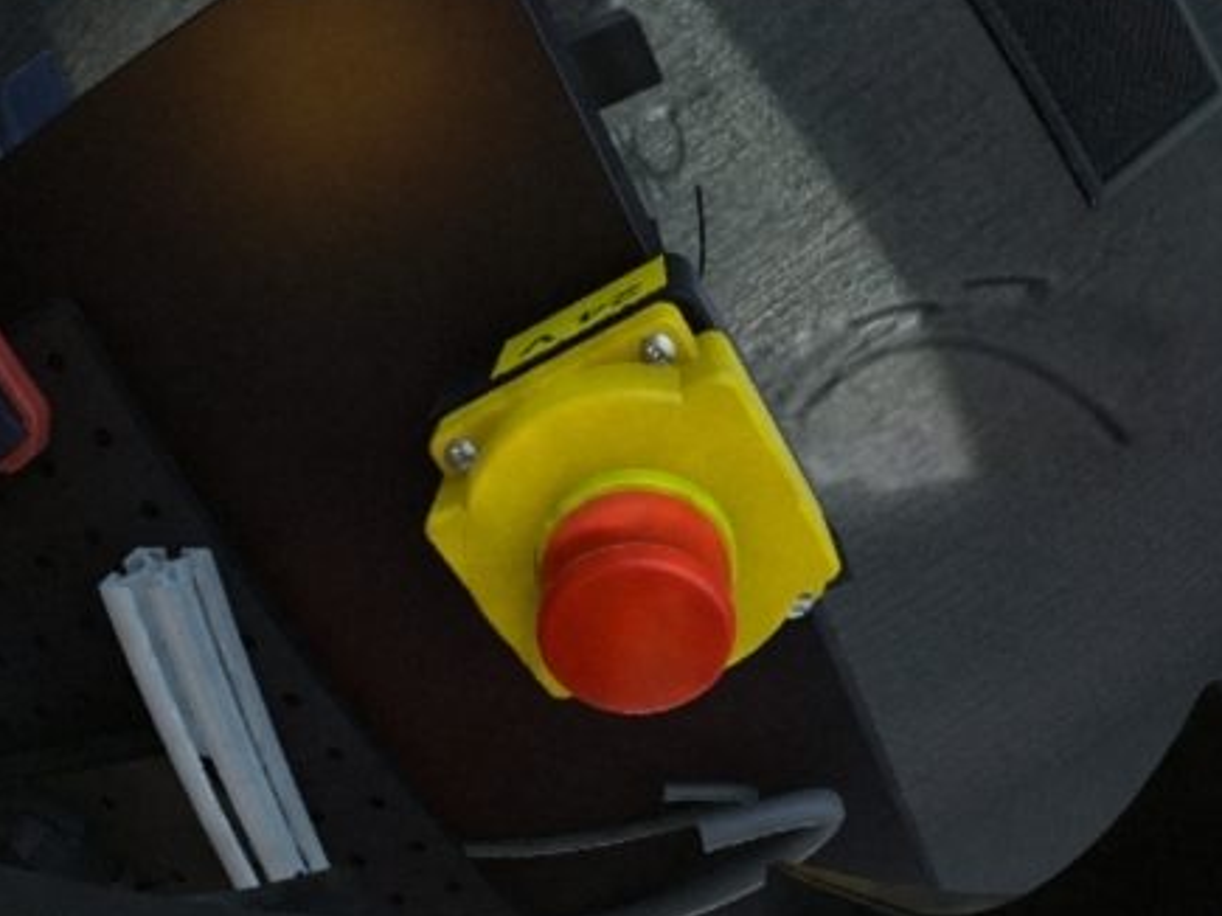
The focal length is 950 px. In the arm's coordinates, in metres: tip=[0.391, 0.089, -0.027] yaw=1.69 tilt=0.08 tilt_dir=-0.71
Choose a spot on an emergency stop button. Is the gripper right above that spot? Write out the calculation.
Emergency stop button: at (585, 436)
Spot straight below the gripper: (577, 640)
Offset right in the picture ≈ 0.002 m
Offset up in the picture ≈ 0.049 m
Picture right, in the arm's axes = (cos(yaw), sin(yaw)) = (cos(1.69), sin(1.69)) = (-0.119, 0.993)
Picture up, in the arm's axes = (-sin(yaw), cos(yaw)) = (-0.993, -0.119)
Move = offset right · picture right + offset up · picture up = 0.002 · (-0.119, 0.993) + 0.049 · (-0.993, -0.119) = (-0.049, -0.004) m
Goal = tip + move = (0.391, 0.089) + (-0.049, -0.004) = (0.342, 0.085) m
Distance to move = √((-0.049)² + (-0.004)²) = 0.049 m
Lined up (within 0.02 m)? 0.049 ≥ 0.02, so no
